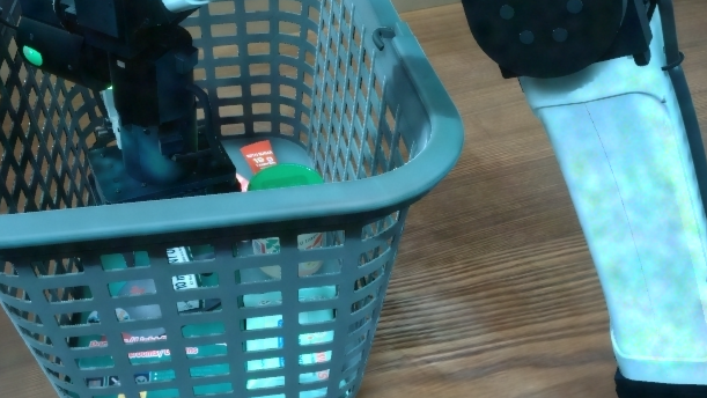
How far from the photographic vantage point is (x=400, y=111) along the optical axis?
451 mm

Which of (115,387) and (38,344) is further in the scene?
(115,387)

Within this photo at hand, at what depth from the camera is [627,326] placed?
0.415 meters

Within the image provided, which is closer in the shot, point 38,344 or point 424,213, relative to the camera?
point 38,344

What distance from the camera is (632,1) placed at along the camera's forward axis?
30.7 centimetres

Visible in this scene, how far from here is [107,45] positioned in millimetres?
440

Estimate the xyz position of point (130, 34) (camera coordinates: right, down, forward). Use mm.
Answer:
(-135, -99, 429)

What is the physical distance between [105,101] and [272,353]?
27.2 centimetres

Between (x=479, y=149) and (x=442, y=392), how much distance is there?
1.120ft

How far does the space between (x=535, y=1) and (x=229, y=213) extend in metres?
0.159

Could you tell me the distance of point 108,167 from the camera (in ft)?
1.762

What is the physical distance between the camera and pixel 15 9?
55.9cm

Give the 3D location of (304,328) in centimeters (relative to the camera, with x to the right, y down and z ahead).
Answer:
(-3.1, 7.8, 44.3)

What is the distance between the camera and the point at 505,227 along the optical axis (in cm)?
75.8

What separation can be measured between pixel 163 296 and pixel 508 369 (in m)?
0.334

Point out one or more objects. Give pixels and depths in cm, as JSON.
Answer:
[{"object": "grey plastic basket", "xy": [74, 237], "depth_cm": 32.3}]

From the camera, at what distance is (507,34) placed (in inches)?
12.70

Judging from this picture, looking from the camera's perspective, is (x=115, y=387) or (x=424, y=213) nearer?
(x=115, y=387)
